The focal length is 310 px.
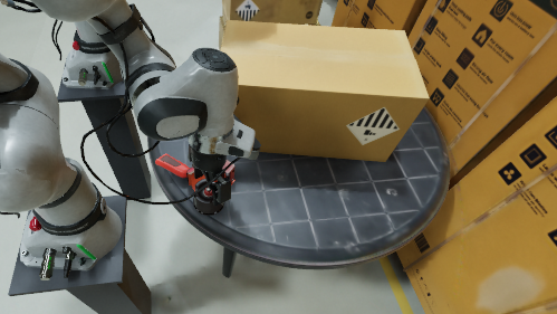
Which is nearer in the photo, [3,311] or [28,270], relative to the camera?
[28,270]

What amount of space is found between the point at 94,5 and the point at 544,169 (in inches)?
38.05

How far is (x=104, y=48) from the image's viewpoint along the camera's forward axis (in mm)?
918

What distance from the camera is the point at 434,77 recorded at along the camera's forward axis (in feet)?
3.772

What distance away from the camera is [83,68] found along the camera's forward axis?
93.9cm

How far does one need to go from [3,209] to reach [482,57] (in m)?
1.145

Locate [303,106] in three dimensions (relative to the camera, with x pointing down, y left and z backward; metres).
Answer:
(-0.118, -0.050, -0.802)

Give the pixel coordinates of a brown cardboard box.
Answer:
(376, 79)

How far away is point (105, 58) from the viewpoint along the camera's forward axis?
93.6 cm

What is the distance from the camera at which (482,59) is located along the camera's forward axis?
993mm

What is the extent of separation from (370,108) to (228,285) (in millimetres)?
950

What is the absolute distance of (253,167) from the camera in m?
0.889

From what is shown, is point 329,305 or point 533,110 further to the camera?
point 329,305

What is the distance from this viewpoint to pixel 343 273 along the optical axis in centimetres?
146.0

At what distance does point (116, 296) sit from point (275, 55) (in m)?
0.802

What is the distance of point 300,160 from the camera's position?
932mm

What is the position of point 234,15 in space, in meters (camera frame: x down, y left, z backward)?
(-0.743, 0.251, -1.728)
